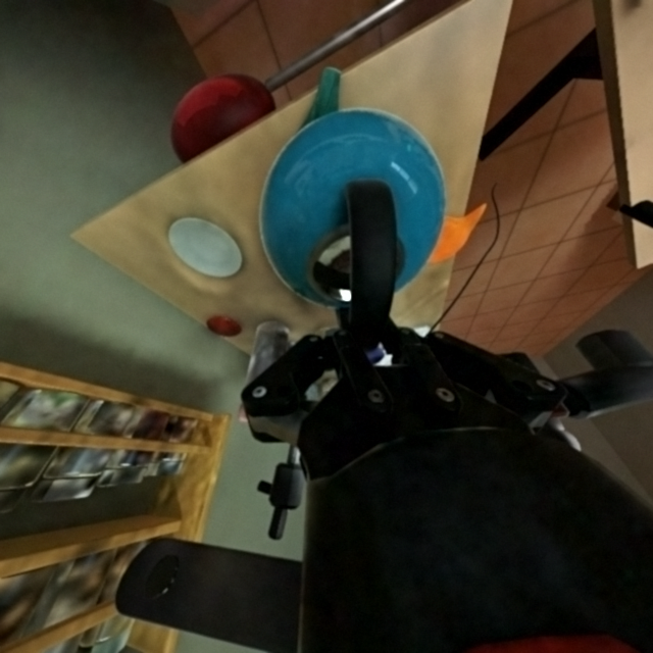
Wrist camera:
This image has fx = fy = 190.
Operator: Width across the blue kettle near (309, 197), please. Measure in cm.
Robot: ~16.9 cm
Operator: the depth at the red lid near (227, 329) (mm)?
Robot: ~447 mm
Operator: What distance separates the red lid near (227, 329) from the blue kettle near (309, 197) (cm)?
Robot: ~38.4 cm
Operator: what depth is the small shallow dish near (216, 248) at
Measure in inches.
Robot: ~11.5 in
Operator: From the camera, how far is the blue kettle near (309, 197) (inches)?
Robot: ~5.9 in
